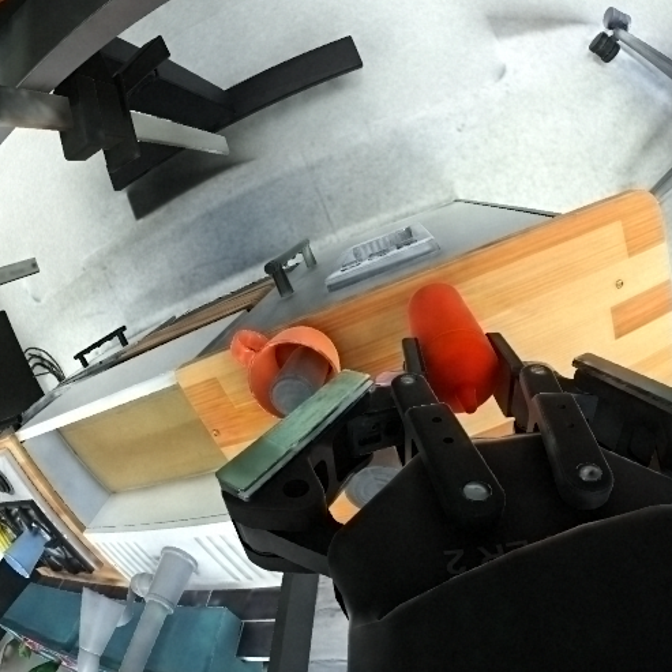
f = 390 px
Could you work out how far sideways the hand must move to line up with the faucet?

25.6 centimeters to the left.

What up/down adjustment of the end effector, in its own frame, centers it on the faucet?

30.3 centimeters down.

What distance along the pointing axis separates the jaws from the faucet?

4.8 centimeters.

